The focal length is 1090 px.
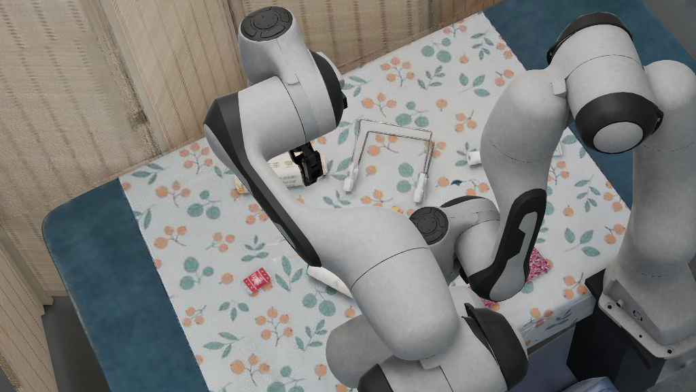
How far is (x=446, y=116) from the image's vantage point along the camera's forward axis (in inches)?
90.52

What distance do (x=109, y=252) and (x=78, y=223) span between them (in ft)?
0.33

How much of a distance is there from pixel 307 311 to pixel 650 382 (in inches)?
32.25

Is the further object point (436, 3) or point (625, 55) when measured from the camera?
point (436, 3)

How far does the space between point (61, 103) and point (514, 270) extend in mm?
1013

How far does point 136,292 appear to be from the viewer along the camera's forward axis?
214.0 centimetres

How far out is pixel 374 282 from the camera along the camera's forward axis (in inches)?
49.84

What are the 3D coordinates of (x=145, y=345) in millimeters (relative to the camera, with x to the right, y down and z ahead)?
(-389, 286, 2080)

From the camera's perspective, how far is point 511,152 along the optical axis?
1.58m

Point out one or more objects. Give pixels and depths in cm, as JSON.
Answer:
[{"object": "bent metal wires", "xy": [424, 181], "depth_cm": 220.9}, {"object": "small red candy packet", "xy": [265, 276], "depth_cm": 212.8}]

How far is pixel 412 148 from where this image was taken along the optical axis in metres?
2.27

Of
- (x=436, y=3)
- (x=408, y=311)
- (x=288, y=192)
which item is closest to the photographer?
(x=408, y=311)

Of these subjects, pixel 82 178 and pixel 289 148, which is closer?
pixel 289 148

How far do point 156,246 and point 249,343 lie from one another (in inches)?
11.61

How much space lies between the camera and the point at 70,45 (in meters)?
2.04

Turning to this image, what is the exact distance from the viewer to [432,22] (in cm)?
262.5

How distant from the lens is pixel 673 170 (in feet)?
5.32

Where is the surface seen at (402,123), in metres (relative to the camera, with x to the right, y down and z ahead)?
(0.114, -0.153, 2.297)
